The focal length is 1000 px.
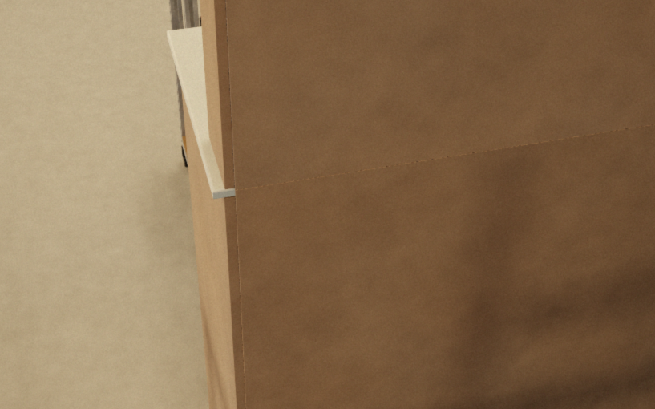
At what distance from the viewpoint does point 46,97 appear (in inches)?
85.23

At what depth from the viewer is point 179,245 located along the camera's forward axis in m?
1.827

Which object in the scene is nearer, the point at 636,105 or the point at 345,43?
the point at 345,43

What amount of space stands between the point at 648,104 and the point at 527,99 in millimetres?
137

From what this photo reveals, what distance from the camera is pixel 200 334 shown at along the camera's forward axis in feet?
5.476

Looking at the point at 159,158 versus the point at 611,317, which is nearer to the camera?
the point at 611,317

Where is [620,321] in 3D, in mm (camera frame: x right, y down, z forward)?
(350, 139, 1191)

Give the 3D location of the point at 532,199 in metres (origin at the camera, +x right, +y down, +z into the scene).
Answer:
(0.208, -0.005, 1.011)

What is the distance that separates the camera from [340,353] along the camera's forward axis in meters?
1.087

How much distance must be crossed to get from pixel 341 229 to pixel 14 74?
4.852ft

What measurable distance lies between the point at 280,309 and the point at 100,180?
1.035 m

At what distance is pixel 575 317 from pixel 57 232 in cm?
104.3

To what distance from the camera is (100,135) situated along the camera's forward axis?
206.7 centimetres

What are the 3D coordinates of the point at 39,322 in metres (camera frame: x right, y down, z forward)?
(-0.477, 0.196, 1.681)

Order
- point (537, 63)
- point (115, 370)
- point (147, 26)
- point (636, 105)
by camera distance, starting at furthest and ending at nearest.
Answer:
point (147, 26) > point (115, 370) > point (636, 105) > point (537, 63)

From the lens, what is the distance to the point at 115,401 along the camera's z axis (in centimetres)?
156.3

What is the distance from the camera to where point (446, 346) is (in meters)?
1.130

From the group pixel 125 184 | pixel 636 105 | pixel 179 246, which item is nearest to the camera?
pixel 636 105

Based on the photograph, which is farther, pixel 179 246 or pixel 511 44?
pixel 179 246

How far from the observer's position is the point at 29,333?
1.664 meters

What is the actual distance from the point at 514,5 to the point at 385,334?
40.4cm

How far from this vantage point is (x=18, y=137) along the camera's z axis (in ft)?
6.748

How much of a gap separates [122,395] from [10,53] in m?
1.044
